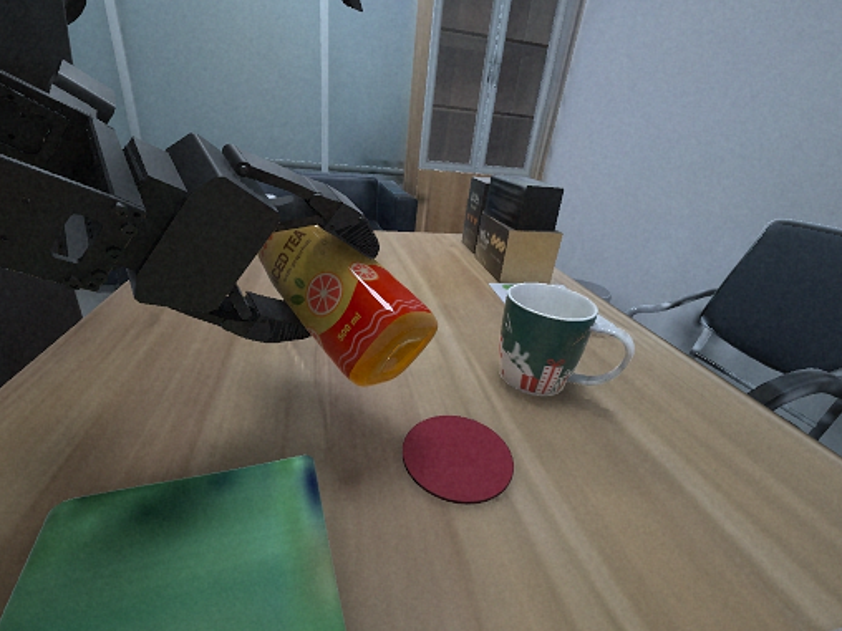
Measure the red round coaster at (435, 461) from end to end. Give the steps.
True size ≈ 9.1 cm
Endpoints: (403, 460), (513, 460)
Apparent size = 513 - 403 = 110 px
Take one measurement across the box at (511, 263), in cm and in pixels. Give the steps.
True size ≈ 9.7 cm
Endpoints: (507, 283), (520, 230)
Apparent size = √((520 - 507)² + (283 - 230)²) = 55 px
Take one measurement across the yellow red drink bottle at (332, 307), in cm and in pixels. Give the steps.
True size ≈ 7.1 cm
Endpoints: (308, 332), (377, 263)
Apparent size = √((377 - 308)² + (332 - 263)²) = 98 px
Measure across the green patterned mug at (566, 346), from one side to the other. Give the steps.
True size ≈ 10.1 cm
Endpoints: (566, 289), (566, 382)
Apparent size = 382 - 289 = 93 px
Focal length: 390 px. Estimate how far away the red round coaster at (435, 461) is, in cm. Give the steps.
Depth = focal length × true size / apparent size = 390 × 9.1 / 110 = 32.3 cm
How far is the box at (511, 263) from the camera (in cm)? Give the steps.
Depth = focal length × true size / apparent size = 390 × 9.7 / 55 = 68.8 cm
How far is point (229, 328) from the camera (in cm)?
25.9
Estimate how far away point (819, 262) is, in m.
1.112
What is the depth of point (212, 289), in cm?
21.9
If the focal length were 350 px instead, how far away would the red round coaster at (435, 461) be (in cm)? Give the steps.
Depth = focal length × true size / apparent size = 350 × 9.1 / 110 = 29.0 cm
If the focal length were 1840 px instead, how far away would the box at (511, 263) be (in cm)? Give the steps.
Depth = focal length × true size / apparent size = 1840 × 9.7 / 55 = 324.5 cm
